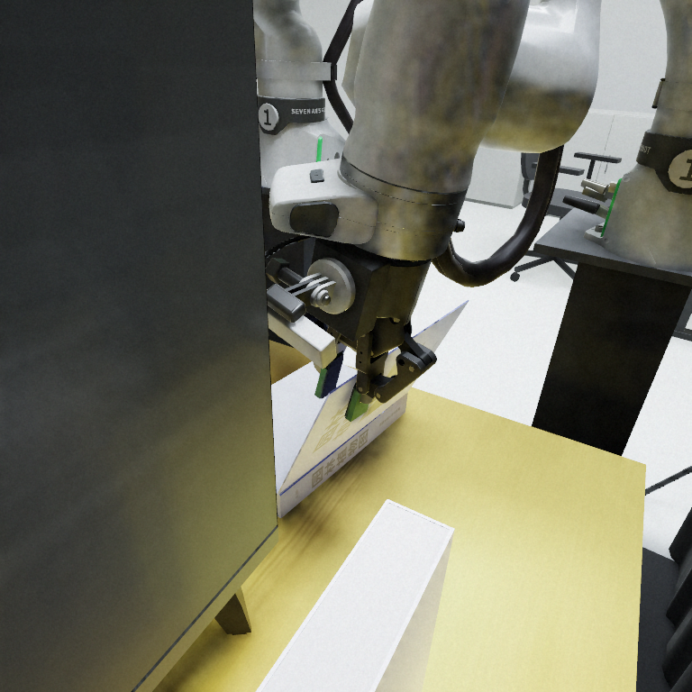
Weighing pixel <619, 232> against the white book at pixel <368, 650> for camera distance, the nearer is the white book at pixel <368, 650>.
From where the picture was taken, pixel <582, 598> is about 47.2 cm away.
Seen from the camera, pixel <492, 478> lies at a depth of 60.4 cm.
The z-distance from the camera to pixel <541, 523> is 54.7 cm.
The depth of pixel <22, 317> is 16.3 cm.
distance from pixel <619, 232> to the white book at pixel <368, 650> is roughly 61.4 cm
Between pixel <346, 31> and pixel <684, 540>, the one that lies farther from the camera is pixel <684, 540>.
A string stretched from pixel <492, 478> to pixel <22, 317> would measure 54.9 cm.
